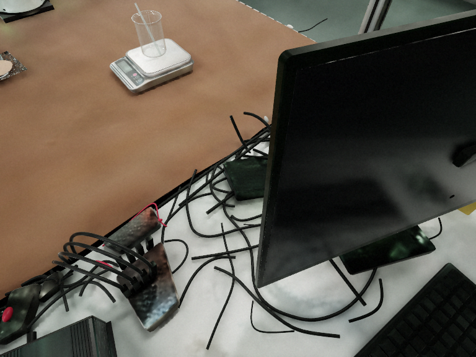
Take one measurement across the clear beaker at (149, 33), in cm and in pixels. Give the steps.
Physical size ≈ 6.8 cm
Edges: (138, 37), (162, 30)
Apparent size = √((162 − 138)² + (37 − 30)²) = 25 px
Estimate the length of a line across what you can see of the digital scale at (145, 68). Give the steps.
Physical size ≈ 20.1 cm
Edges: (118, 77), (185, 50)
Apparent size = √((185 − 118)² + (77 − 50)²) = 72 px
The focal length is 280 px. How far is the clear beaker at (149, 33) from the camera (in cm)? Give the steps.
Depth = focal length × physical size ÷ apparent size = 280 × 6.8 ÷ 25 = 76.2 cm
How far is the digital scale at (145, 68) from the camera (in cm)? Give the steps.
Depth = focal length × physical size ÷ apparent size = 280 × 20.1 ÷ 72 = 78.2 cm
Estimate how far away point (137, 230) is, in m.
0.513
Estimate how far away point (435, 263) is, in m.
0.504
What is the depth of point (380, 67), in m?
0.176
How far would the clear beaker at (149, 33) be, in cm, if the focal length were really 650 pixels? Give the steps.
Depth = focal length × physical size ÷ apparent size = 650 × 6.8 ÷ 25 = 176.8 cm
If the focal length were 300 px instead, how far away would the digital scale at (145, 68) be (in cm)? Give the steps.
Depth = focal length × physical size ÷ apparent size = 300 × 20.1 ÷ 72 = 83.8 cm
